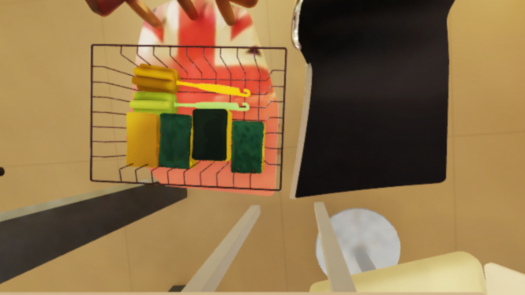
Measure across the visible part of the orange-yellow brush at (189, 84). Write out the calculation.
Physical span ≈ 23.6 cm
Endpoints: (134, 75), (250, 95)
Span in the image = √((250 - 134)² + (95 - 75)²) = 118 px
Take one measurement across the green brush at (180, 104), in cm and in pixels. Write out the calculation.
Physical span ≈ 23.5 cm
Endpoints: (129, 102), (248, 108)
Span in the image = √((248 - 129)² + (108 - 102)²) = 119 px
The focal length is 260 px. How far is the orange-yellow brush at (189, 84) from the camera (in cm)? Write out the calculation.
Depth = focal length × physical span / span in the image = 260 × 23.6 / 118 = 52.0 cm
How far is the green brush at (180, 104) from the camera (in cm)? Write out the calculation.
Depth = focal length × physical span / span in the image = 260 × 23.5 / 119 = 51.3 cm
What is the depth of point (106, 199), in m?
0.757
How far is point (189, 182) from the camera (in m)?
0.583
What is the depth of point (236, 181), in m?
0.573
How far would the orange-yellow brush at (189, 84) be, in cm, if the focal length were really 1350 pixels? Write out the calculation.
Depth = focal length × physical span / span in the image = 1350 × 23.6 / 118 = 270.0 cm
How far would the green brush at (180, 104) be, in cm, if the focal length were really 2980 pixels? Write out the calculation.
Depth = focal length × physical span / span in the image = 2980 × 23.5 / 119 = 588.5 cm
